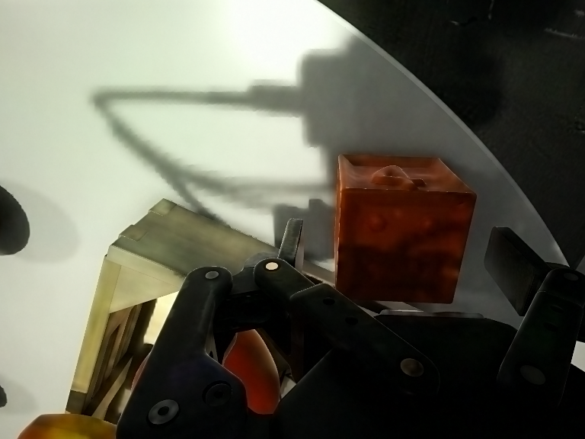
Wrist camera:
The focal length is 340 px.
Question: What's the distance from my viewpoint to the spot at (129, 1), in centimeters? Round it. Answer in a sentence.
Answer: From the viewpoint of this photo, the spot at (129, 1) is 16 cm away.

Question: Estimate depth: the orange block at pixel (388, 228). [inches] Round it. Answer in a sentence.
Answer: The camera is separated from the orange block at pixel (388, 228) by 6 in.

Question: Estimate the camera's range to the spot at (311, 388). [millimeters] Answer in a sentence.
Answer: The estimated depth of the spot at (311, 388) from the camera is 75 mm.

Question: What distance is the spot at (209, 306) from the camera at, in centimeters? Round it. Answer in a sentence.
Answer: The spot at (209, 306) has a depth from the camera of 10 cm.

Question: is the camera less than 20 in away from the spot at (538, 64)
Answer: No.

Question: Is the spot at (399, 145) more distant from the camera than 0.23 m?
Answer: No.

